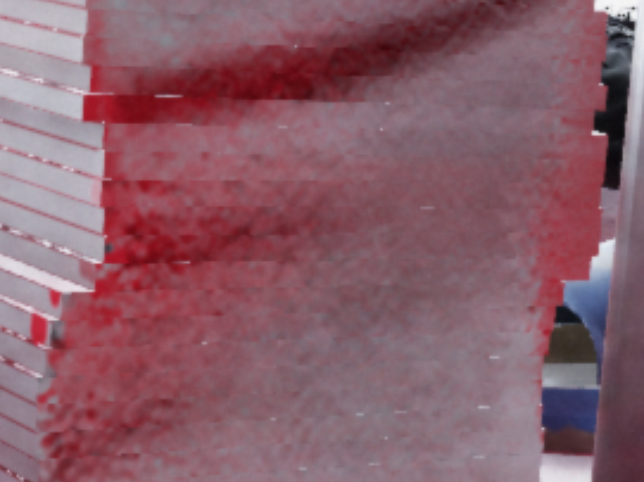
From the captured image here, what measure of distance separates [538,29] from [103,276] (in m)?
0.118

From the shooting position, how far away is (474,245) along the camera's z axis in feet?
1.836

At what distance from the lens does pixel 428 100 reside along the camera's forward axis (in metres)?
0.547

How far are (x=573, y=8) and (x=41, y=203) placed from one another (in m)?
0.128

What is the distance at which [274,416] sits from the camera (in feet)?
1.764

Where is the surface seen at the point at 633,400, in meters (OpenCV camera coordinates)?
(0.038, 0.019, 0.302)

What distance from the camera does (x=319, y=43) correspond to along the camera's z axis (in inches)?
20.92

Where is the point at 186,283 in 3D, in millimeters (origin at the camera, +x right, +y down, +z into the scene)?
(-28, 9, 521)

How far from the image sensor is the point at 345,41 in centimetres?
53.4

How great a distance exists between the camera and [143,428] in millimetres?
521

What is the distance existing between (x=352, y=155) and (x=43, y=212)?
0.220 feet

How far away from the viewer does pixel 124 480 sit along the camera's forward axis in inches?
20.48

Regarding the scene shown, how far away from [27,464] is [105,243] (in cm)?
4.8

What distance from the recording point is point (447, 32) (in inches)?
21.51

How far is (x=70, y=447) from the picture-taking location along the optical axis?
512 mm

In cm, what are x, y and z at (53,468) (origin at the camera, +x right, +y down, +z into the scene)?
(-5.4, 4.6, 51.1)
